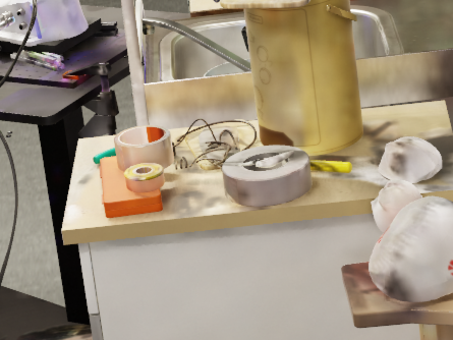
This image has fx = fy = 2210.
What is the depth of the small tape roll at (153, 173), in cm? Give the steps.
Actual size: about 6.2 cm
Edge pixels: (125, 177), (163, 177)
Size in the image = 163 - 125 = 38 px
Distance from the camera = focal length * actual size / size in the image = 2210 * 6.2 / 38 = 360.6 cm
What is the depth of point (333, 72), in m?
3.681
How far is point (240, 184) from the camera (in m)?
3.541
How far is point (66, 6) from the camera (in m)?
4.527
